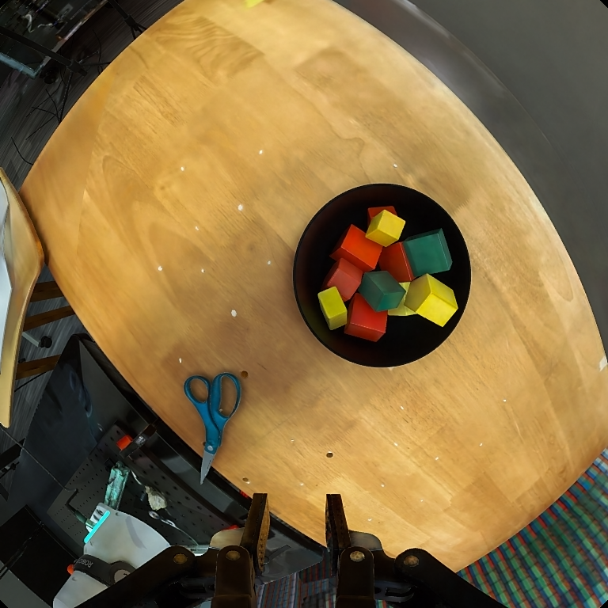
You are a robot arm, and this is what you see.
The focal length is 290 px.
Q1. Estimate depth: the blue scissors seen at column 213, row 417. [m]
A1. Close to 0.347 m.

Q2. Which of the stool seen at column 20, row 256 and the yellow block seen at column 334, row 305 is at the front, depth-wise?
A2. The yellow block.

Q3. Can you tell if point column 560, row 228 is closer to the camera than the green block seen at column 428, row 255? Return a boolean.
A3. false

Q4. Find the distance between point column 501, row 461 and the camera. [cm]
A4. The depth is 35.2 cm.

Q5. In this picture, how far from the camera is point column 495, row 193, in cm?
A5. 29.7 cm from the camera.

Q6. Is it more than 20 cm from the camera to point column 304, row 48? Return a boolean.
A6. true

